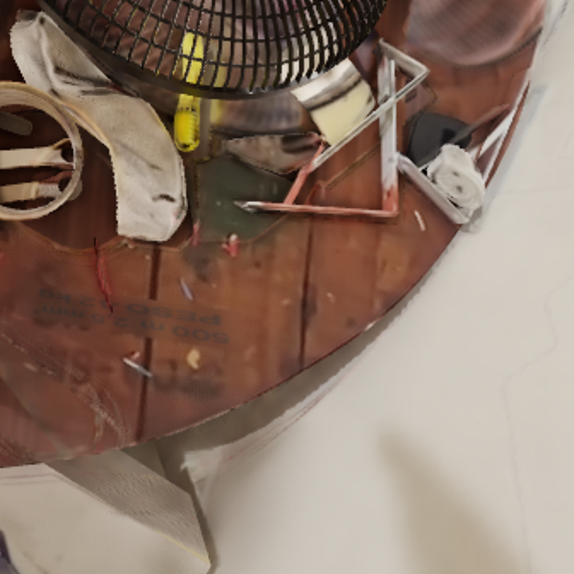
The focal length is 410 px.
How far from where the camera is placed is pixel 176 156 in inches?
11.13

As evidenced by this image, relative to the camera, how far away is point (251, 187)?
1.100ft

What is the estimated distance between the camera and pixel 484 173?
16.98 inches

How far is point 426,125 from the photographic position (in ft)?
1.345

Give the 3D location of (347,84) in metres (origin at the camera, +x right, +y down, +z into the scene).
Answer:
(0.045, -0.186, 0.354)

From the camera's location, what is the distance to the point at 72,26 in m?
0.212

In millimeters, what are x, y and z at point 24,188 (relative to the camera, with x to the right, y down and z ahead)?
(-189, -76, 247)

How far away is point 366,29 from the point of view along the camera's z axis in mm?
308

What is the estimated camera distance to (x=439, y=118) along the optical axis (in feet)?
1.366

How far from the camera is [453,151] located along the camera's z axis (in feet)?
1.289

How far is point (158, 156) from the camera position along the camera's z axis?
0.274 metres
